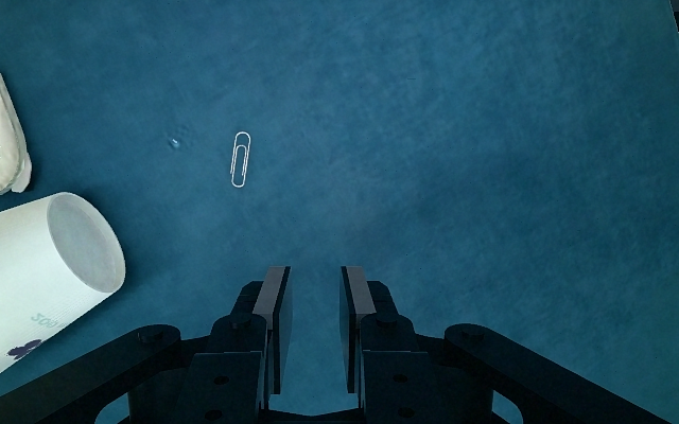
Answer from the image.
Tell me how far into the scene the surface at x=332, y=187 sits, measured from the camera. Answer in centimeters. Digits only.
25.5
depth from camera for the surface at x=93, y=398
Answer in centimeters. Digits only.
8.7
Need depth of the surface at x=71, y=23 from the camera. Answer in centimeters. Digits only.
23.0
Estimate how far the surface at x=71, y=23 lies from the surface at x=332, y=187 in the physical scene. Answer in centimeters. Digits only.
14.5
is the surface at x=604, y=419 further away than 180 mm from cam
No
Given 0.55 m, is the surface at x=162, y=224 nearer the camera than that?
Yes
